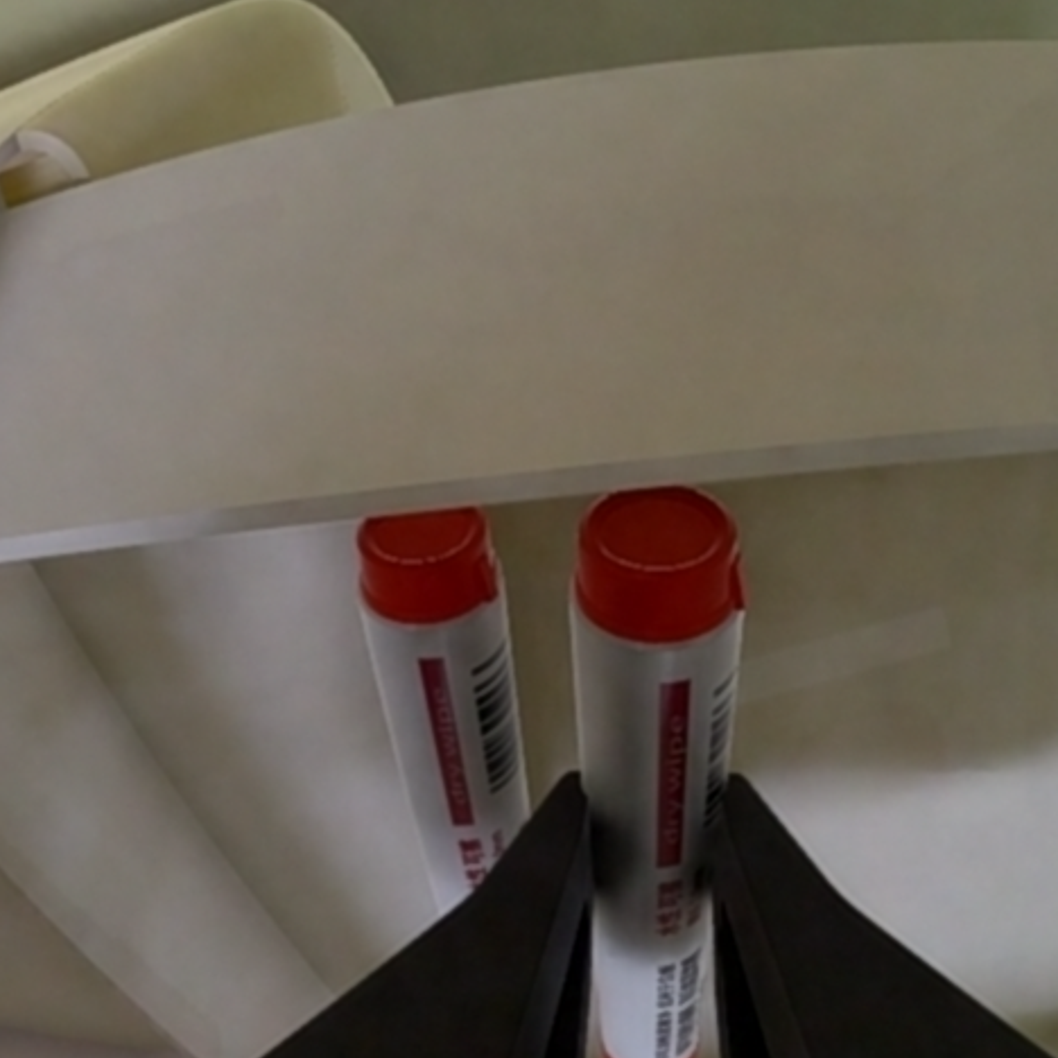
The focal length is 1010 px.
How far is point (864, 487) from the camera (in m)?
0.106
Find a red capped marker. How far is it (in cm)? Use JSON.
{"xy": [636, 647], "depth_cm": 8.3}
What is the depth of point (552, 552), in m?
0.112
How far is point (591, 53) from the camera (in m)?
0.222
